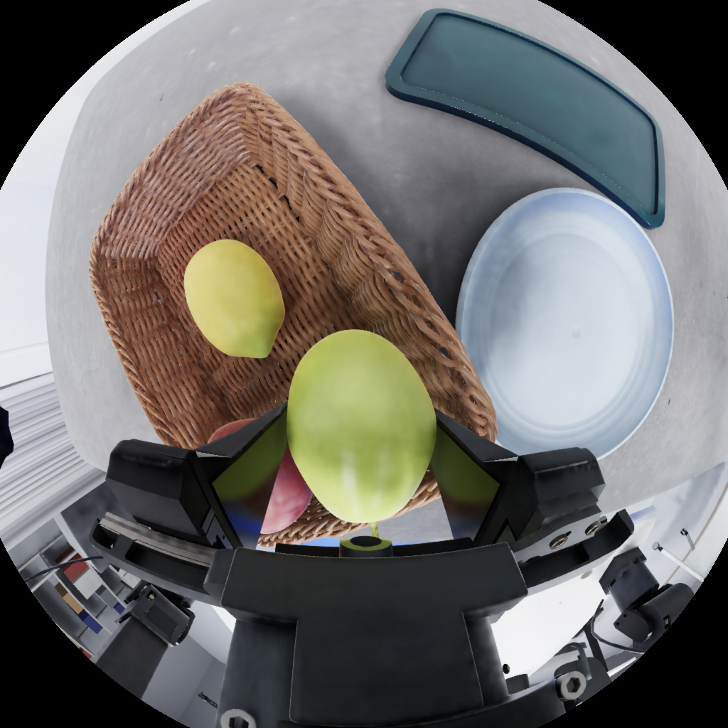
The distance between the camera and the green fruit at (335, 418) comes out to 4 inches.
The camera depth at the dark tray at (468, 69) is 5 inches.
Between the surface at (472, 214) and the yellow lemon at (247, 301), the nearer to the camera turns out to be the yellow lemon at (247, 301).
